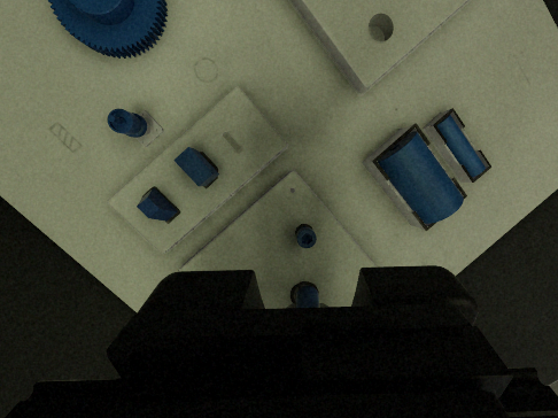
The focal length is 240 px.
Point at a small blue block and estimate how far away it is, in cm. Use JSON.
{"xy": [153, 204], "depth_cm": 14.6}
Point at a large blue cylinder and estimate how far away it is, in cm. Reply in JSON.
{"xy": [439, 194], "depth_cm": 15.6}
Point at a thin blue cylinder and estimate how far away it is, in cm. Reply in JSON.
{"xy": [448, 129], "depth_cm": 17.0}
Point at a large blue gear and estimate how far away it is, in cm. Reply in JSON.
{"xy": [107, 23], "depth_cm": 14.2}
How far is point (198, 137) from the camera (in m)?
0.16
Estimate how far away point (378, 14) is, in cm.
15.6
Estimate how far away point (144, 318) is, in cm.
4.0
